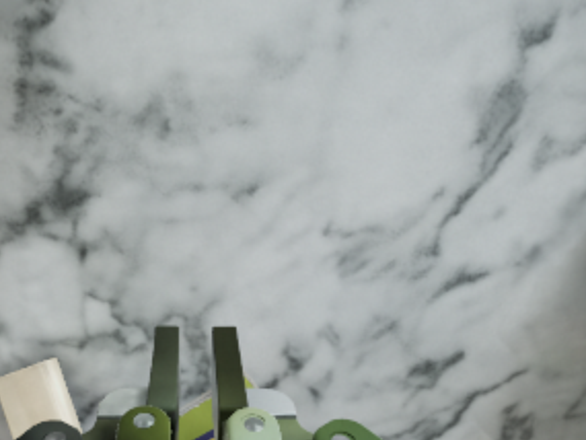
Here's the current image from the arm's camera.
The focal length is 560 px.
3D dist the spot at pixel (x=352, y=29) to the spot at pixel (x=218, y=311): 4.7 in.
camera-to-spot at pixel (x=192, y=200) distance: 8.7 in.
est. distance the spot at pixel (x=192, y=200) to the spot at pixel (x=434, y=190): 3.8 in.
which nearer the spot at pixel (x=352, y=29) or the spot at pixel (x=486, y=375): The spot at pixel (x=352, y=29).
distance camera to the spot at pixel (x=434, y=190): 9.5 in.
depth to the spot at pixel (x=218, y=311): 9.4 in.
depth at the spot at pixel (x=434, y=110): 9.1 in.
